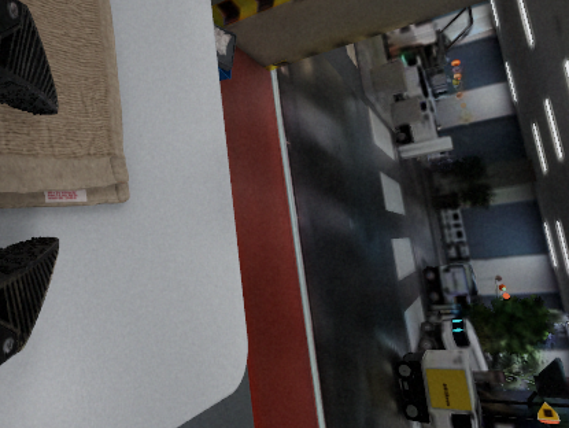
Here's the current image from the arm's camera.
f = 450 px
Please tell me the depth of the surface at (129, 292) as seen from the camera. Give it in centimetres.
27.6

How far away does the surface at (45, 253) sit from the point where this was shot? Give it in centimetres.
16.0

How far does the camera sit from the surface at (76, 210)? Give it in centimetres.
24.2

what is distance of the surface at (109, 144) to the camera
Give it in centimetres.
25.8

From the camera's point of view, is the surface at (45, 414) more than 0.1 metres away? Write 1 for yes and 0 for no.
1

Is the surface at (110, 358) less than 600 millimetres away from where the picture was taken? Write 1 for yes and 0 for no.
1

